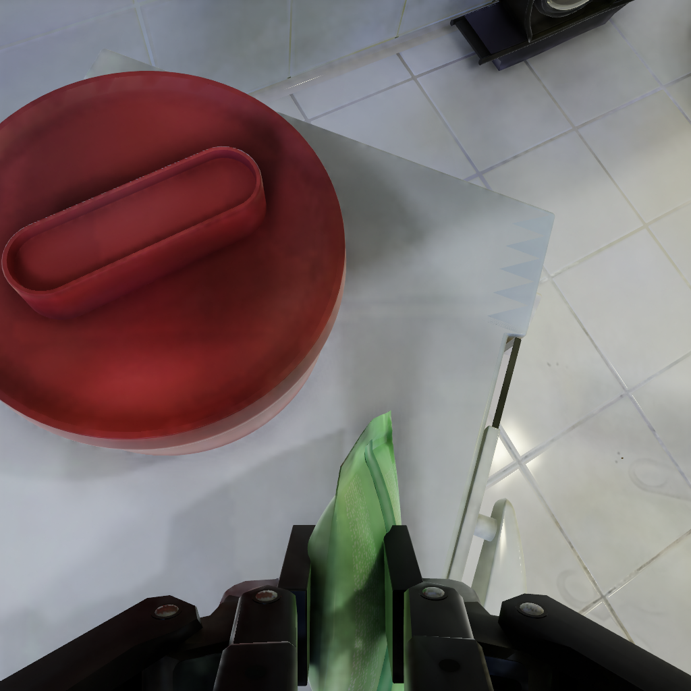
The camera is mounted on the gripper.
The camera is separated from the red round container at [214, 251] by 0.171 m.
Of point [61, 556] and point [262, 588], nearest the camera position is point [262, 588].
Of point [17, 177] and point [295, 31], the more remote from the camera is point [295, 31].
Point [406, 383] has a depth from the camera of 0.227 m.
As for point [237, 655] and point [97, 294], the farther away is point [97, 294].
